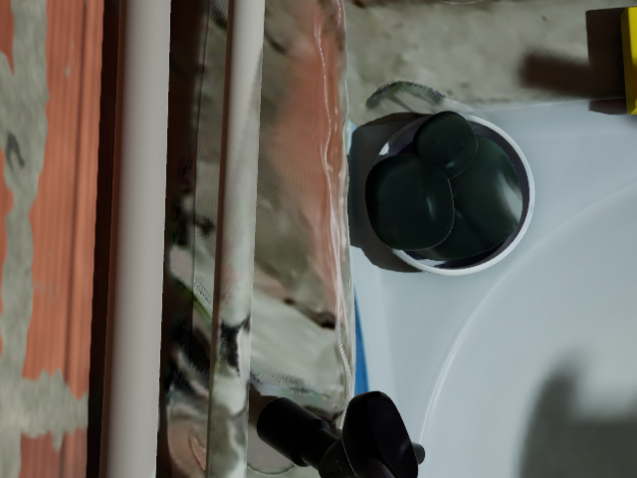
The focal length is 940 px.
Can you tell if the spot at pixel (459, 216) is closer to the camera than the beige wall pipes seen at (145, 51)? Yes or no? No
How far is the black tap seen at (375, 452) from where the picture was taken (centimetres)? It's about 41.4 cm away.
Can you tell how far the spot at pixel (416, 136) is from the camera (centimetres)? Looks like 64.4 cm.
